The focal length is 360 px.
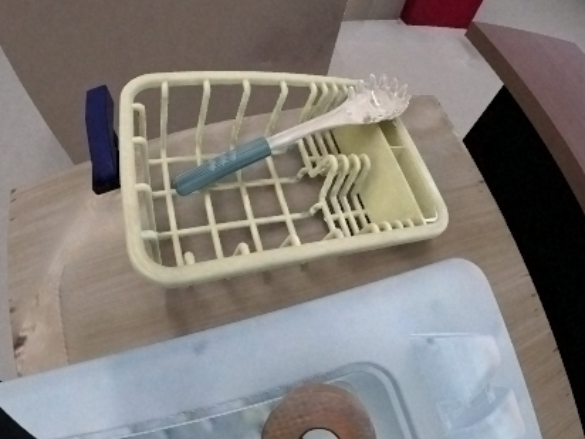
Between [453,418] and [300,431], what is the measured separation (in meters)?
0.086

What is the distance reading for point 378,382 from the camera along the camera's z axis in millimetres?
130

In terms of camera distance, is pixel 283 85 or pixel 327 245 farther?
pixel 283 85

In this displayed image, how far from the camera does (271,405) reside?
161 millimetres

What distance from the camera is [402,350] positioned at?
0.416 ft

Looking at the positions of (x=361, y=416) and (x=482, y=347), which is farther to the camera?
(x=482, y=347)

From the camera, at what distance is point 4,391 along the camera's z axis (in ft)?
0.350

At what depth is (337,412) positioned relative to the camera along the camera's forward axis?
65 mm

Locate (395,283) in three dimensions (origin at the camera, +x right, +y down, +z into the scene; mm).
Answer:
(42, 26, 139)

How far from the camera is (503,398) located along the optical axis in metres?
0.102

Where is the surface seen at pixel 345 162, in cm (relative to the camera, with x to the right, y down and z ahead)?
(3.3, -3.6, 22.1)

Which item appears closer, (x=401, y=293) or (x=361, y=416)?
(x=361, y=416)

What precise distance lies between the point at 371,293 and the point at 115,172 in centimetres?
20.2

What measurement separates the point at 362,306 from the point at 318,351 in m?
0.025

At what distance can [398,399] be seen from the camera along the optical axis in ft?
0.403

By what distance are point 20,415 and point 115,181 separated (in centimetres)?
17.2

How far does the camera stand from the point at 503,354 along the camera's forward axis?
0.127m
